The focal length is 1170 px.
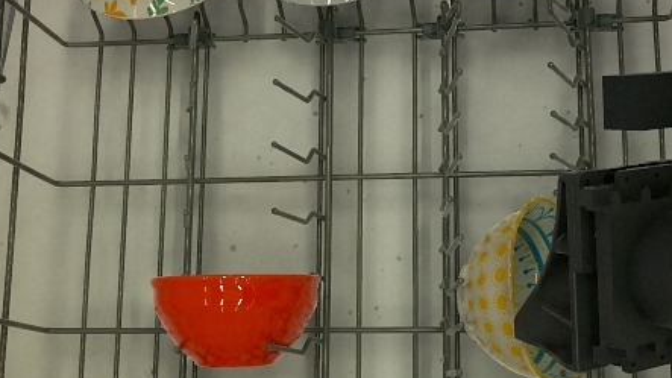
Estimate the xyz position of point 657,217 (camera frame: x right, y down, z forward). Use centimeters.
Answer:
(15.6, 1.4, 56.5)

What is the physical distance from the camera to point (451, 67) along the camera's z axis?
2.871 feet

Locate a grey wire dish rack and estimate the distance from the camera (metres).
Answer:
[325, 37], 0.842 metres

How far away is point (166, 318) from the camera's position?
2.444ft

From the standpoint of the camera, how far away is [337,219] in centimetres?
86.4

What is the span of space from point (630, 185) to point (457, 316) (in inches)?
9.93

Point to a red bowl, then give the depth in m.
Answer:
[226, 305], 0.720 m

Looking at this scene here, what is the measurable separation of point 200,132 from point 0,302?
200 mm

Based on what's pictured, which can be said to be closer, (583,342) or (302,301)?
(583,342)

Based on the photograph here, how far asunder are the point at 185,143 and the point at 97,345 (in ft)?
0.542

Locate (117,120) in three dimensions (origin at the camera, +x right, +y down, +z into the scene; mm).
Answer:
(-170, -53, 908)

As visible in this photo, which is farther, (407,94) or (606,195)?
(407,94)

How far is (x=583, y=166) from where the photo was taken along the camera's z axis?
803 mm

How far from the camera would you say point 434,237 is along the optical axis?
0.850 metres

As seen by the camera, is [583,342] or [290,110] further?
[290,110]

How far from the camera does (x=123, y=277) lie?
2.772 ft

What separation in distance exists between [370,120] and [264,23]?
11.6 centimetres

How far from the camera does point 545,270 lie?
61.4 cm

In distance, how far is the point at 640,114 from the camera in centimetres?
51.9
